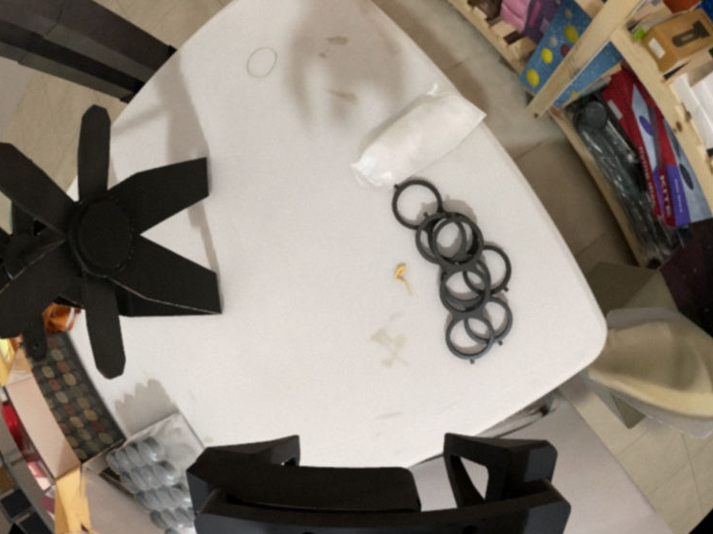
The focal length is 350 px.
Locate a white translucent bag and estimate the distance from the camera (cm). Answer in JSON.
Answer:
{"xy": [437, 113], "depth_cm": 34.1}

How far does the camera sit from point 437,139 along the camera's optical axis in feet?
1.14

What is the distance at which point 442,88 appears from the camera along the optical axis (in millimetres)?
353

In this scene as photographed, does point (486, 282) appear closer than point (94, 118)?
No

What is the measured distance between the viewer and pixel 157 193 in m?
0.32

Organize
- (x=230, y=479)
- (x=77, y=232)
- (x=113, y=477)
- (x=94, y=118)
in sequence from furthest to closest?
(x=113, y=477), (x=94, y=118), (x=77, y=232), (x=230, y=479)

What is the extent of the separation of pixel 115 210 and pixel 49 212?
6.4 centimetres

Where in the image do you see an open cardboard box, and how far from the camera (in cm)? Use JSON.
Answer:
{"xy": [38, 403], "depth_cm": 53.6}

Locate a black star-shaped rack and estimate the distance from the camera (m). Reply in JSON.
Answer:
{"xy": [44, 262], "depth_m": 0.191}

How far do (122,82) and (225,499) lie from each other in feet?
2.47

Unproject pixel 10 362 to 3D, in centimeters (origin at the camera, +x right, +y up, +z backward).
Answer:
(-90.5, -24.9, -55.6)

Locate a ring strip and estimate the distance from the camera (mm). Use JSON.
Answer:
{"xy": [459, 268], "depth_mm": 353}

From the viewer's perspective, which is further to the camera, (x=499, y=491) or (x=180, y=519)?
(x=180, y=519)

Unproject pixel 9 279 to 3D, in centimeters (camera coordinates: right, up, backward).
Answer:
(-40.7, -1.4, -26.0)

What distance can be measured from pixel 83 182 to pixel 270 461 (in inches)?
10.94

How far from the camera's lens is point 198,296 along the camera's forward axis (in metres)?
0.38

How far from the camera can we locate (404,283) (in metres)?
0.38

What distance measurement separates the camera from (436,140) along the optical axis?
34.8 cm

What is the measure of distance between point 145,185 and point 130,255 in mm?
76

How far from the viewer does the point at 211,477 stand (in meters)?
0.09

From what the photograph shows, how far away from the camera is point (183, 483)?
401 mm
